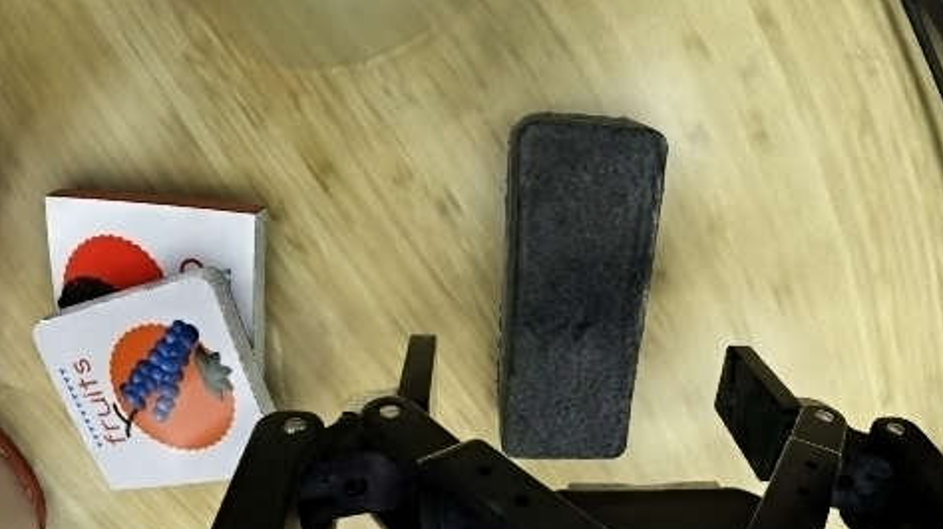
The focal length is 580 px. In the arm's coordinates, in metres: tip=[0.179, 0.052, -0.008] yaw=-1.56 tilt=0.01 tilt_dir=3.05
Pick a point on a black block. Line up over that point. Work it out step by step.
Black block: pixel (573, 394)
Where the gripper would land: (567, 316)
Offset right in the picture ≈ 0.005 m
Offset up in the picture ≈ -0.031 m
Picture right, in the arm's axes = (cos(yaw), sin(yaw)) = (cos(-1.56), sin(-1.56)) = (0.011, -1.000)
Picture up, in the arm's axes = (-sin(yaw), cos(yaw)) = (1.000, 0.011)
Move = offset right · picture right + offset up · picture up = 0.005 · (0.011, -1.000) + (-0.031) · (1.000, 0.011) = (-0.031, -0.005) m
Goal = tip + move = (0.179, 0.052) + (-0.031, -0.005) = (0.148, 0.047) m
Length of the move = √((-0.031)² + (-0.005)²) = 0.031 m
Already lined up (within 0.02 m)? 0.031 ≥ 0.02, so no
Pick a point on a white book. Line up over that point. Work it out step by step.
White book: pixel (166, 370)
Where the gripper would land: (567, 316)
Offset right in the picture ≈ -0.153 m
Offset up in the picture ≈ -0.029 m
Picture right, in the arm's axes = (cos(yaw), sin(yaw)) = (cos(-1.56), sin(-1.56)) = (0.011, -1.000)
Picture up, in the arm's axes = (-sin(yaw), cos(yaw)) = (1.000, 0.011)
Move = offset right · picture right + offset up · picture up = -0.153 · (0.011, -1.000) + (-0.029) · (1.000, 0.011) = (-0.031, 0.153) m
Goal = tip + move = (0.179, 0.052) + (-0.031, 0.153) = (0.148, 0.205) m
Length of the move = √((-0.031)² + 0.153²) = 0.156 m
Already lined up (within 0.02 m)? 0.156 ≥ 0.02, so no
